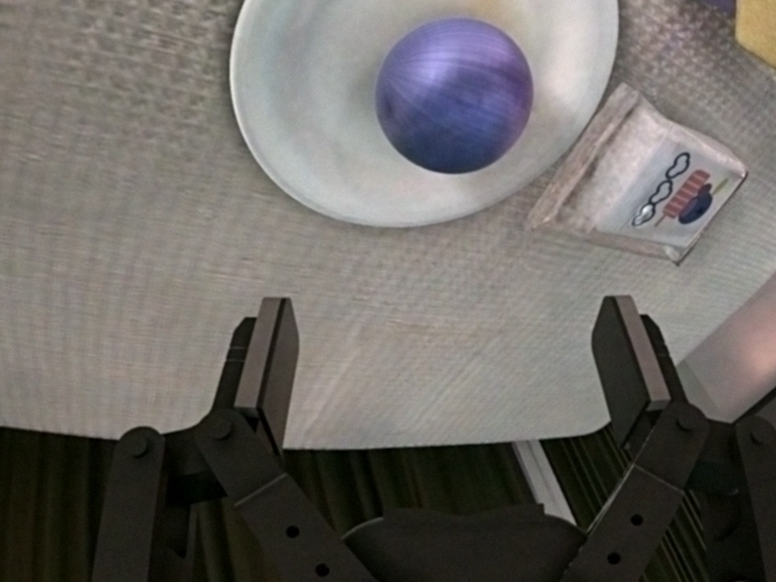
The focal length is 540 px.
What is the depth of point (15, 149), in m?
0.190
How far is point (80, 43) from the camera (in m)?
0.172
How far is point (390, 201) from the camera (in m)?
0.265
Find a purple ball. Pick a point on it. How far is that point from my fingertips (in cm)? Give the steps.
Where the fingertips would meet: at (447, 304), depth ≈ 15.1 cm
Purple ball: at (432, 86), depth ≈ 17.6 cm
Ahead = object depth − fingertip depth = 17.6 − 15.1 = 2.5 cm
Right of the fingertips ≈ -0.3 cm
Down from the fingertips ≈ -7.0 cm
Total distance = √(ahead² + right² + down²) = √(2.5² + (-0.3)² + (-7.0)²) = 7.4 cm
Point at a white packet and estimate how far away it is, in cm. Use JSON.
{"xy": [655, 185], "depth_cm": 28.7}
